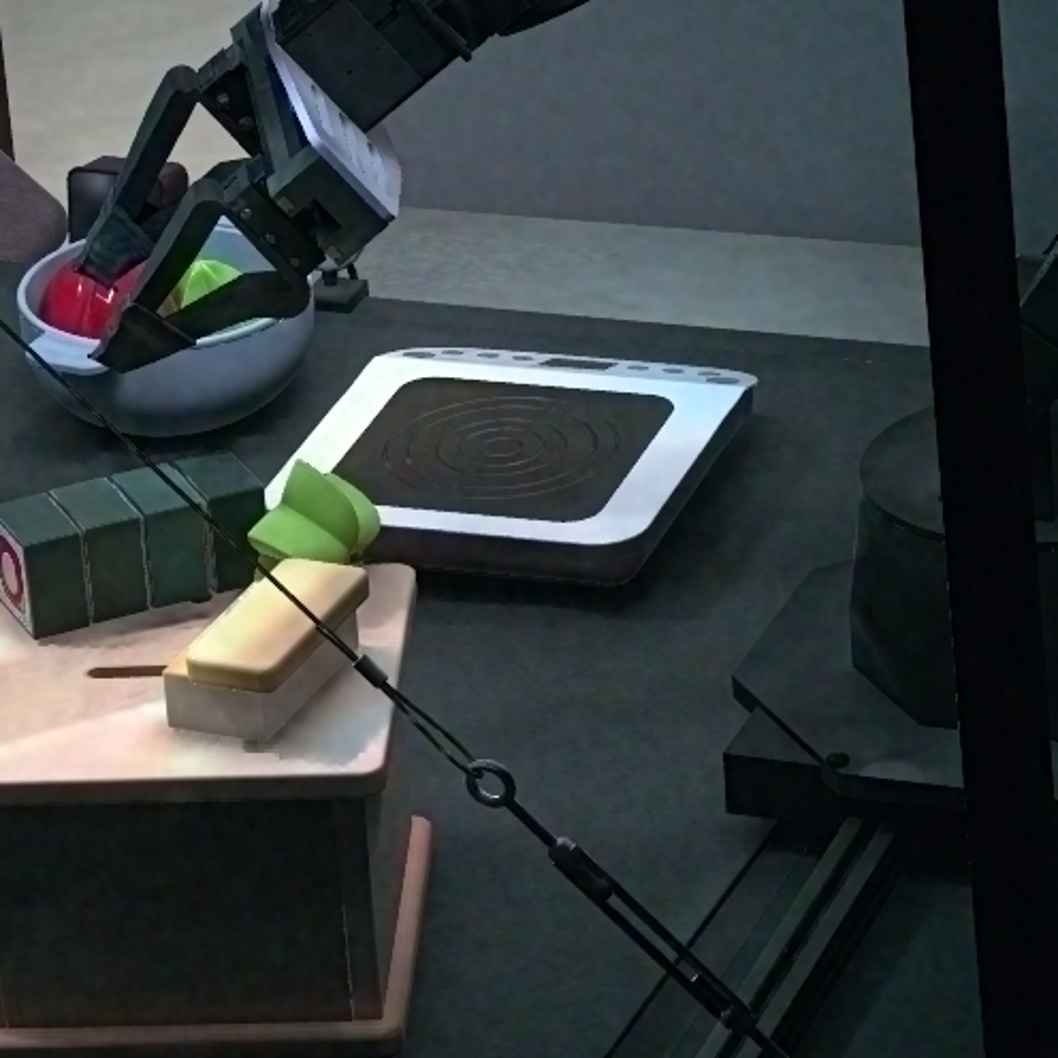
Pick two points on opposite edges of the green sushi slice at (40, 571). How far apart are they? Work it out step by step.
Actual span ≈ 4.9 cm
Edge pixels: (31, 497), (48, 637)
Span in pixels = √((48 − 31)² + (637 − 497)²) = 141 px
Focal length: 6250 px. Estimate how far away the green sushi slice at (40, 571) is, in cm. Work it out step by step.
Distance = focal length × actual span / span in pixels = 6250 × 4.9 / 141 = 217.2 cm
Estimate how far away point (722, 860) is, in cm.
215.8
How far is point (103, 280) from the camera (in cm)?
220.1
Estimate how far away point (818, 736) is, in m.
2.149
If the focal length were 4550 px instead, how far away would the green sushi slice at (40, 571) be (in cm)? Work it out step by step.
Distance = focal length × actual span / span in pixels = 4550 × 4.9 / 141 = 158.1 cm
